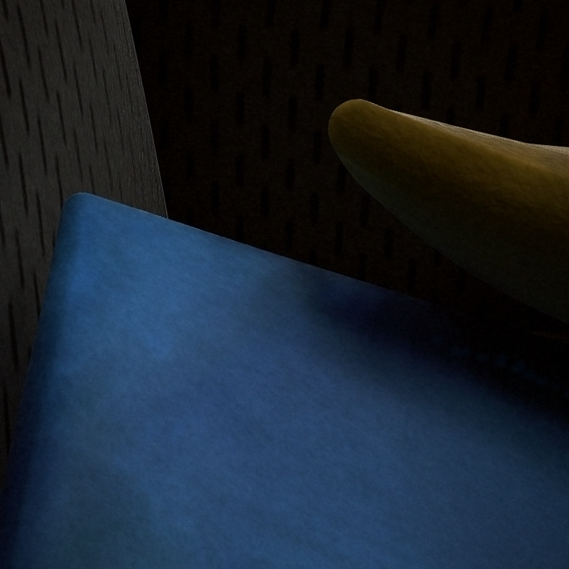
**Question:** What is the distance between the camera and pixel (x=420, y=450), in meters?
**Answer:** 0.352 meters

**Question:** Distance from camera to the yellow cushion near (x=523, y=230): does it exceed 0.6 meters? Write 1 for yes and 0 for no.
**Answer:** 0

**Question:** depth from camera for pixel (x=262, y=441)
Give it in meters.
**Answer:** 0.338 meters

